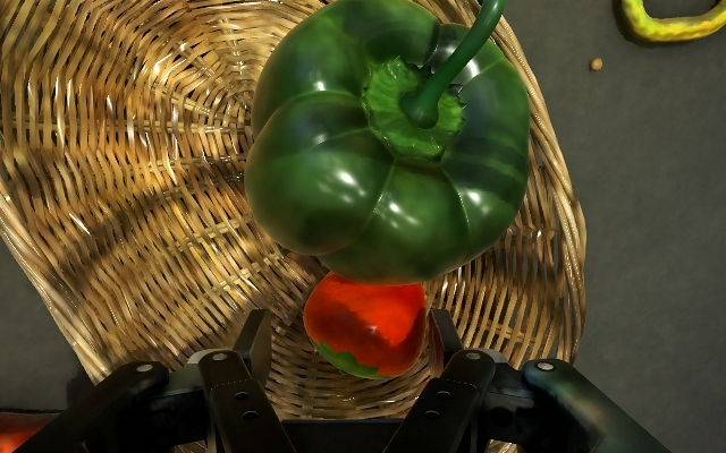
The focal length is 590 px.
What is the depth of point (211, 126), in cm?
21.3
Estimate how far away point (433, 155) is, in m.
0.154
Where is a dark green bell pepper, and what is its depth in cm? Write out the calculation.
Location: (431, 153)
Endpoints: (254, 143), (528, 143)
Span in the image = 528 - 254 = 274 px
True span ~ 7.2 cm
Depth = focal length * true span / span in the image = 590 * 7.2 / 274 = 15.5 cm
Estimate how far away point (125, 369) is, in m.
0.153
